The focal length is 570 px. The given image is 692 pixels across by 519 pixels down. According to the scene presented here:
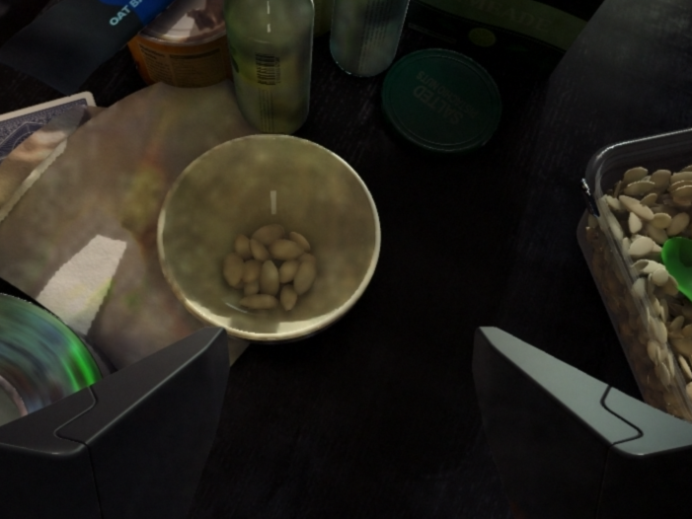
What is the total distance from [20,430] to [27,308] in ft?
0.81

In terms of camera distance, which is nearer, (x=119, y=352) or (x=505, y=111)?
(x=119, y=352)

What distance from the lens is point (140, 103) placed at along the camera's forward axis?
1.208 feet

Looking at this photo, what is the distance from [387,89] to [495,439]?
337mm

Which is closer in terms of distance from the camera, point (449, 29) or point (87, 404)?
point (87, 404)

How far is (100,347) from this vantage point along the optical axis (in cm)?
32.3

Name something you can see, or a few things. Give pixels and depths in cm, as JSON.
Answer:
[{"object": "green round lid", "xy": [449, 99], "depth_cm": 40.3}, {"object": "seed", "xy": [270, 279], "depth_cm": 33.9}, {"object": "snack packet", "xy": [74, 28], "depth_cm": 31.8}, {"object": "bowl", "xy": [321, 208], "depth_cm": 34.2}]

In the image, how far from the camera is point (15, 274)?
1.085ft

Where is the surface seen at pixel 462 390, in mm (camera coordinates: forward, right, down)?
(342, 71, 79)

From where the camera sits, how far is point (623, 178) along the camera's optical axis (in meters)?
0.34

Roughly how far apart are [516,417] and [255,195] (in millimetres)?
272

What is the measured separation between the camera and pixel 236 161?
0.32 metres

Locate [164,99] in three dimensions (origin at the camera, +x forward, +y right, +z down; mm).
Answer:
(371, -118, -104)

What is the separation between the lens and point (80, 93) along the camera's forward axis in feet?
1.25

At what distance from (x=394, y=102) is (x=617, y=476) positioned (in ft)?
1.18

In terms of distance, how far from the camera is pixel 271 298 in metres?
0.34

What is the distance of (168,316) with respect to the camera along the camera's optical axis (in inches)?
13.21

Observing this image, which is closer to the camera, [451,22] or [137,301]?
[137,301]
